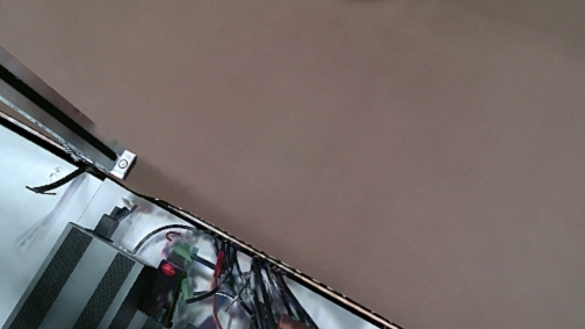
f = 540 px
Pixel (195,299) further away than pixel (189,126)?
a) Yes
b) No

b

Find the real distance, not the image one, between pixel (183,280) and pixel (576,201).
a) 988 mm
b) 509 mm
c) 262 mm

b

Estimate how far from the lens pixel (504,217) is.
a) 685 mm
b) 1052 mm

a

Where along the depth axis is pixel (183,280), counting from the camera?
a) 712 mm
b) 1274 mm

a

Guess how far pixel (524,226) is from the lens.
a) 339 mm
b) 679 mm

b

How far is pixel (576,201) from me, looking through this camera?
a) 680 mm
b) 1301 mm

a

For this image, determine the depth of pixel (575,155).
a) 432 mm
b) 698 mm

b

What's the as-the-crow-flies distance from pixel (504,217) to pixel (524,226)?
a) 6 mm
b) 12 mm
c) 25 mm

c

